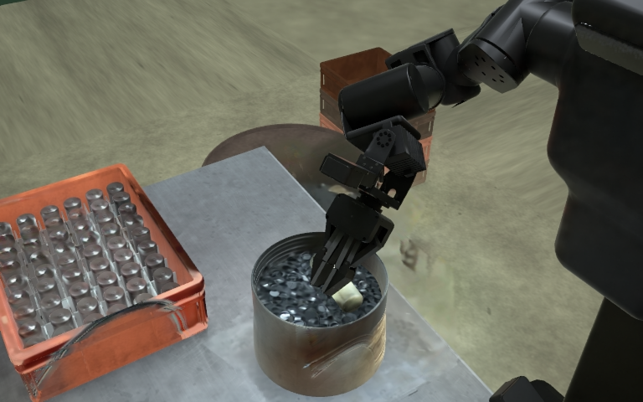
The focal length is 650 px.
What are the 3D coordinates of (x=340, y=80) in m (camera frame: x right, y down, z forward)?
(0.074, -0.472, 2.570)

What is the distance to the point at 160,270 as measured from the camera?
1136 mm

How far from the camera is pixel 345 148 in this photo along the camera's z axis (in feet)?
7.994

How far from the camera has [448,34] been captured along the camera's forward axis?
1139 mm

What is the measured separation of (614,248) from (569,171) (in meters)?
0.114

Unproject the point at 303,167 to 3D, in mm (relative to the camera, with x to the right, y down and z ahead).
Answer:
(-64, -118, 2335)

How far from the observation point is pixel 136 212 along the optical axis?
127.6 centimetres

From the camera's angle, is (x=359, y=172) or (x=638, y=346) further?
(x=638, y=346)

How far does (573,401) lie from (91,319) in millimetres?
915

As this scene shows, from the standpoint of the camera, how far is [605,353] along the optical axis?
1.166 metres

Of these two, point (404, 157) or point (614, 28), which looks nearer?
point (614, 28)

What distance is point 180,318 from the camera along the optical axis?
1109 millimetres

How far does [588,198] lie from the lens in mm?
816

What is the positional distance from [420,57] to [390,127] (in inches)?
11.01

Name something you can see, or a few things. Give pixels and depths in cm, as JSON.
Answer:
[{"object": "cylindrical container", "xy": [322, 370], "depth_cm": 99.7}]

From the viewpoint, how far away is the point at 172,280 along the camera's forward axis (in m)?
1.138

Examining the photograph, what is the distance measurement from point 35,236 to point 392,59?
72.7cm

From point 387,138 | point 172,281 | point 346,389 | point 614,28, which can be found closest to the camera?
point 614,28
